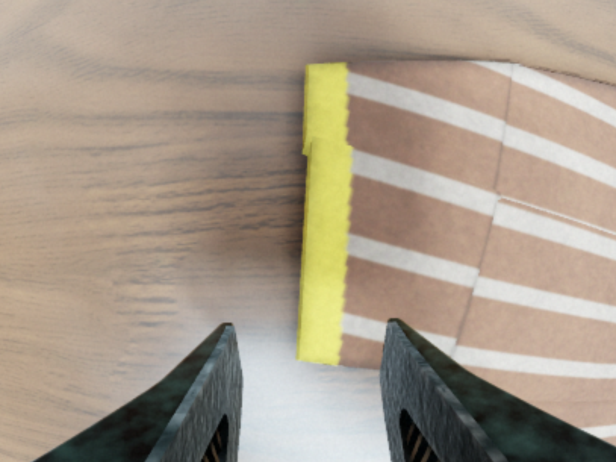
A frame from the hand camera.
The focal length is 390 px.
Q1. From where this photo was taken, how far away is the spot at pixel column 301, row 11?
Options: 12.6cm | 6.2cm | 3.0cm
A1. 12.6cm

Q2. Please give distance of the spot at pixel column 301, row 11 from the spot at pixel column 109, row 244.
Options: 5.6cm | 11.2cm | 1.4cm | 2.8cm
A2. 11.2cm

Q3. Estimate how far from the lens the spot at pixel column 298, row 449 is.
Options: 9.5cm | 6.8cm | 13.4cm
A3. 13.4cm

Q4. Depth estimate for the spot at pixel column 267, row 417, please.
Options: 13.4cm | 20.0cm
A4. 13.4cm

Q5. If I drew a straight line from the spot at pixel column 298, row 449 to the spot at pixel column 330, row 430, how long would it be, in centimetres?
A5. 1.5cm

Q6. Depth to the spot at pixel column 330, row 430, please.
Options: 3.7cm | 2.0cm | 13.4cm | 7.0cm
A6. 13.4cm

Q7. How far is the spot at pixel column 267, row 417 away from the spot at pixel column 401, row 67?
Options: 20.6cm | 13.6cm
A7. 13.6cm

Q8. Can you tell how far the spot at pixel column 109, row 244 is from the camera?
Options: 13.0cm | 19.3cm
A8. 13.0cm

